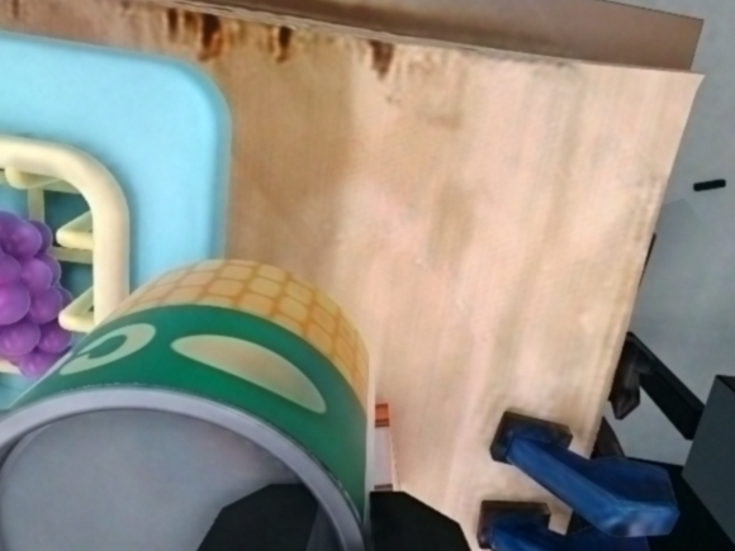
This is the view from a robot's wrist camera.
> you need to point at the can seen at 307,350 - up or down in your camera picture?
Up.
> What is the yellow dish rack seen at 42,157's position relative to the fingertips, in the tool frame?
Left 0.08 m; up 0.05 m; forward 0.07 m.
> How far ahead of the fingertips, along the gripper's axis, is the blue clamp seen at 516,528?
0.15 m.
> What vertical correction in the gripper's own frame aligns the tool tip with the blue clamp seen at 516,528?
Down 0.14 m.
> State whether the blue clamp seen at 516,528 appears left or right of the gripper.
Right.
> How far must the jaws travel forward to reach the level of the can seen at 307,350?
0.02 m.
